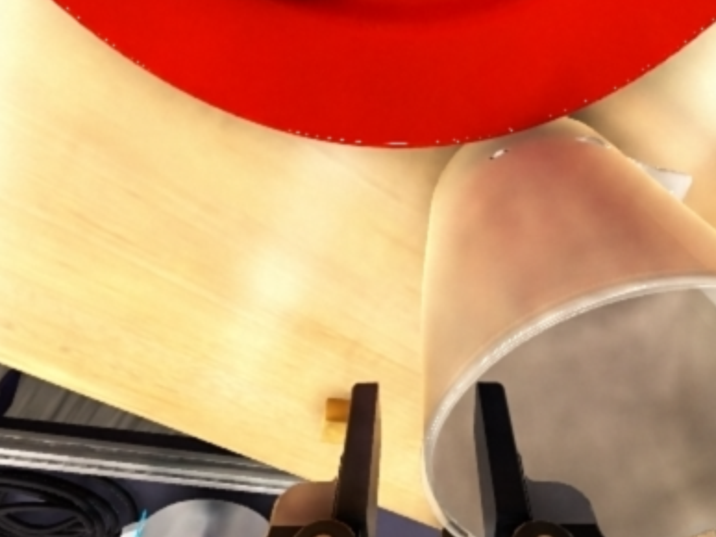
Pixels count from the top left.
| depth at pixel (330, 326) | 26.2 cm |
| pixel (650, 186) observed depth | 14.9 cm |
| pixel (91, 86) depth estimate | 20.4 cm |
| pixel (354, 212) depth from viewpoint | 23.0 cm |
